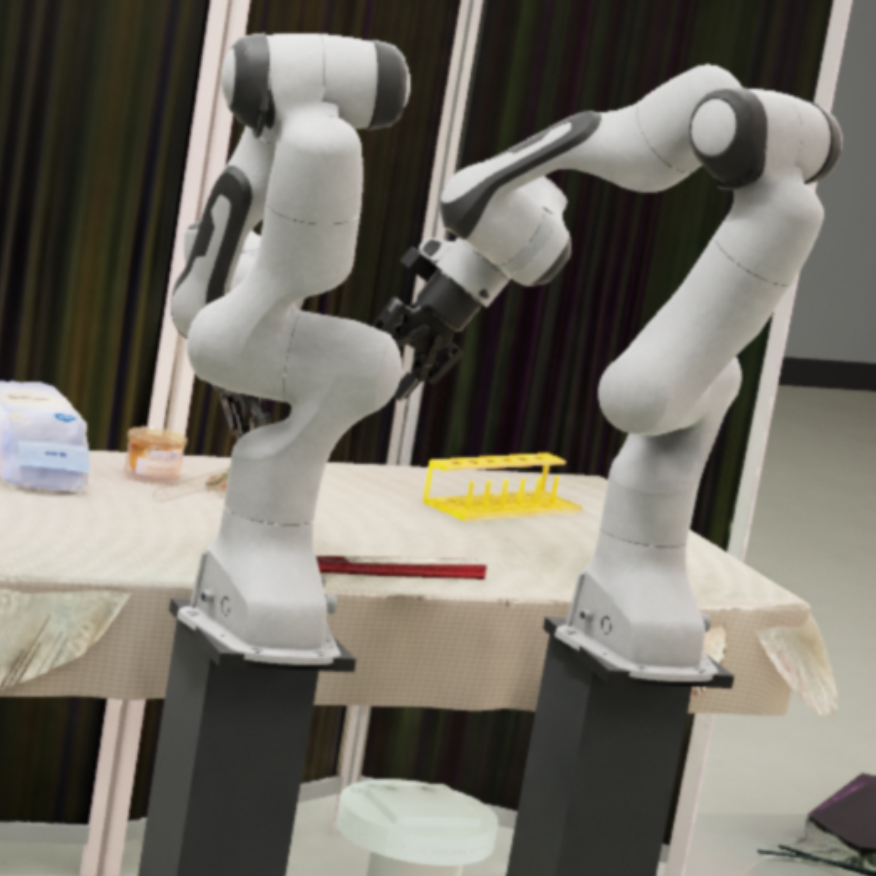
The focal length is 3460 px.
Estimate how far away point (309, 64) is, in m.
3.978
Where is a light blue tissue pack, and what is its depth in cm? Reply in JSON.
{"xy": [51, 459], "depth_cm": 463.1}
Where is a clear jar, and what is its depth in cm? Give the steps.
Location: (163, 469)
Edges: (125, 460), (181, 467)
Size in pixels = √((181 − 125)² + (467 − 460)²) = 56 px
Physical size ≈ 7.8 cm
Distance = focal length × physical size / size in pixels = 3460 × 7.8 / 56 = 481.9 cm
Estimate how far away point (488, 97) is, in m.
5.379
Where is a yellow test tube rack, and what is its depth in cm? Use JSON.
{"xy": [506, 501], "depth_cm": 494.8}
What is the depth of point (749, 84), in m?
5.288
